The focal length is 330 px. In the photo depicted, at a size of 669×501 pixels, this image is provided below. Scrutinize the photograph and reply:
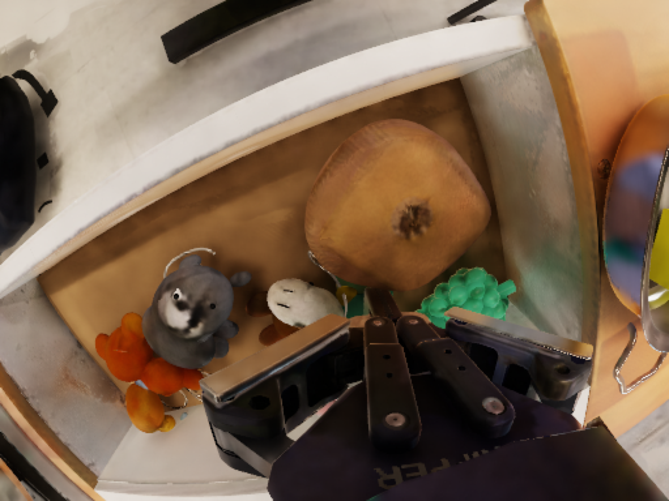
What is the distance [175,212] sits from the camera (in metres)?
0.179

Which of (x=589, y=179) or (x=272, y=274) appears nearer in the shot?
(x=589, y=179)

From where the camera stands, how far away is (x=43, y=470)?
0.137 m

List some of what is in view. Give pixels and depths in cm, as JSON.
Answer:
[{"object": "grey plush toy", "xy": [191, 304], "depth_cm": 14.8}, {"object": "brown round plush toy", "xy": [373, 183], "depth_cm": 11.5}, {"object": "silver pan", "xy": [622, 219], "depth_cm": 7.4}]

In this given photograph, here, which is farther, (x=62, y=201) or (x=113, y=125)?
(x=62, y=201)

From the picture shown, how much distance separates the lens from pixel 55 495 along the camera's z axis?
0.450ft

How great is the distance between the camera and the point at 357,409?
8.0 centimetres

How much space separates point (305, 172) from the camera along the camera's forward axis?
0.174m

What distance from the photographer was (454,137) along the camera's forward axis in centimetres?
16.8

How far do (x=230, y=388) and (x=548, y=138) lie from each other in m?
0.137

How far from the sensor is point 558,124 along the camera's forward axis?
94mm

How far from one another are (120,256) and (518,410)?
0.736 feet

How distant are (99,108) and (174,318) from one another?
2.391 ft

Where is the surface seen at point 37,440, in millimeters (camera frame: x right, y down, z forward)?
(-211, 135, 139)

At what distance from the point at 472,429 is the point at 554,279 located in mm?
106

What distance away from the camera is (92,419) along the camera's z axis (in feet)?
0.620

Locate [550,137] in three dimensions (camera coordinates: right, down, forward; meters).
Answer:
(0.082, -0.043, 0.102)

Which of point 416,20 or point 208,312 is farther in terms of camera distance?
point 416,20
